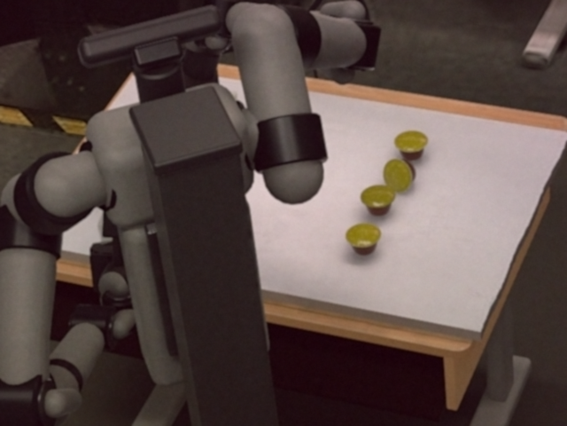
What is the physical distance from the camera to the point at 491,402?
142.04 inches

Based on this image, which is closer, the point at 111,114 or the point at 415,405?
the point at 111,114

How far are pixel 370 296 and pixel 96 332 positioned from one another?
1.531ft

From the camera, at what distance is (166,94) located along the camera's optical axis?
2432 millimetres

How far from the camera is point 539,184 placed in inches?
125.40

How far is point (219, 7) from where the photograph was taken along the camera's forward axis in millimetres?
2962

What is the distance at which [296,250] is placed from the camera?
10.229 feet

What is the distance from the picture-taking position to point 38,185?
2.47 meters

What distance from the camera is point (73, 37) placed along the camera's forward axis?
184.90 inches

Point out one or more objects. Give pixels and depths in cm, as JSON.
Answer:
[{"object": "green-lidded pod", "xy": [400, 174], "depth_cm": 318.6}]

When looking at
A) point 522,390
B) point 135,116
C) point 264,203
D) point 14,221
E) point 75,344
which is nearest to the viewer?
point 135,116

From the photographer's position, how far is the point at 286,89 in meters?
2.51

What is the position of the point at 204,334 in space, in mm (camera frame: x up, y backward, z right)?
(-152, -2477, -100)

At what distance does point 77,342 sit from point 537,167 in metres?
0.89

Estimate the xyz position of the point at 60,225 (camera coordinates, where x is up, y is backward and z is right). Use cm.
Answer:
(-1.6, -248.2, -28.0)

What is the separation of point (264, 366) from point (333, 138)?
2.813ft

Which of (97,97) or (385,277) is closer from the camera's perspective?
(385,277)

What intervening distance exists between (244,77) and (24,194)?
31.7 centimetres
